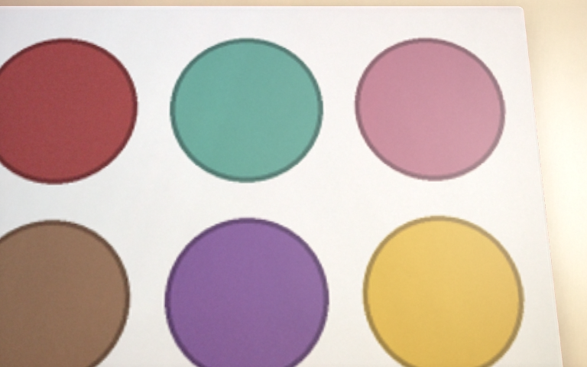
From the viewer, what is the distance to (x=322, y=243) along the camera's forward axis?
0.100 metres

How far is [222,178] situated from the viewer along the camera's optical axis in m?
0.102

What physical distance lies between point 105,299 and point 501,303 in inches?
2.17

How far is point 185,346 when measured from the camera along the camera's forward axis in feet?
0.314

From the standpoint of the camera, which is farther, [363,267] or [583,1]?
[583,1]

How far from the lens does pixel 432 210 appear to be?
0.333 feet

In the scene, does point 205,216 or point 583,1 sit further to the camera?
point 583,1

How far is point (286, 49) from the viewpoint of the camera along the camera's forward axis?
0.107 metres

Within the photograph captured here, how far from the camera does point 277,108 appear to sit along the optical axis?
10.5 cm

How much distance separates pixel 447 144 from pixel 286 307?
0.034m

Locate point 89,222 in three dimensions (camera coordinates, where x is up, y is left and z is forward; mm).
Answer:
(-6, 29, 99)

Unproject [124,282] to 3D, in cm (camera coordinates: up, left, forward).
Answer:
(-1.4, 2.3, 9.7)

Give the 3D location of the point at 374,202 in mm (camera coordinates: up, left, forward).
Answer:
(-3, -12, 102)

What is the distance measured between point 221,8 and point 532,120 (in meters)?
0.050

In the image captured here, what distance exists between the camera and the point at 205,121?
10.4cm

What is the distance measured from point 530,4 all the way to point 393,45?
5.0cm

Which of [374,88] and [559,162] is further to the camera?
[559,162]

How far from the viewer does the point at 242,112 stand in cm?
10.4

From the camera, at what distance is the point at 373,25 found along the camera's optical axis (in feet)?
0.356

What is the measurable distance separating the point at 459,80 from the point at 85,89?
2.22 inches

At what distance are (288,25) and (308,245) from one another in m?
0.034
